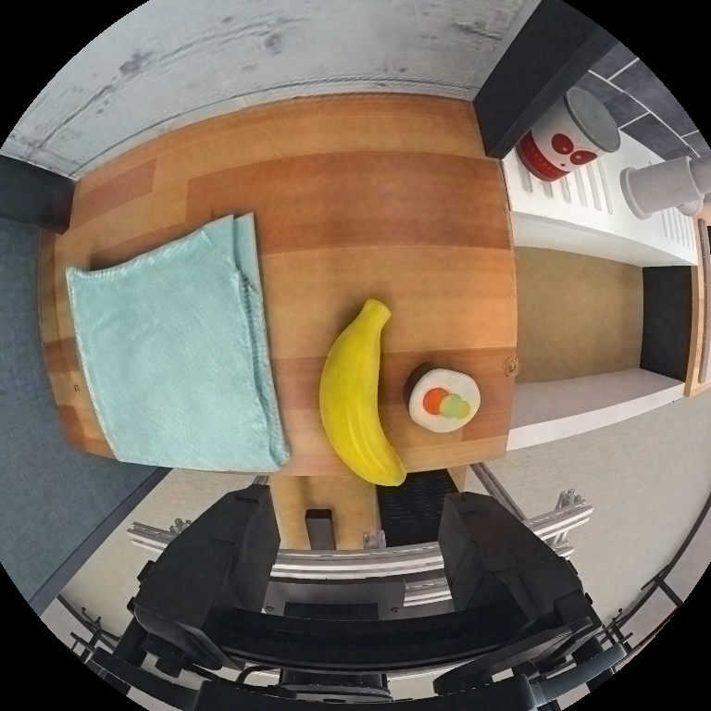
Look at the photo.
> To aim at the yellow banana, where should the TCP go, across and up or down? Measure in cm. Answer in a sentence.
Before approaching the yellow banana, the arm must first move 0.6 centimetres left and 2.0 centimetres up.
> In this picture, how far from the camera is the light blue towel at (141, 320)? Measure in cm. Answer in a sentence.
Along the camera's viewing axis, the light blue towel is 13.8 centimetres out.
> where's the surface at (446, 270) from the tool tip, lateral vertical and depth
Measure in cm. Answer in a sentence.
Expressed in the hand's own frame, the displacement to the surface at (446, 270) is 5.0 centimetres right, 7.8 centimetres up and 9.0 centimetres forward.
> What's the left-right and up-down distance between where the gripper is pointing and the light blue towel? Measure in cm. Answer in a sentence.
Before approaching the light blue towel, the arm must first move 13.2 centimetres left and 5.5 centimetres up.
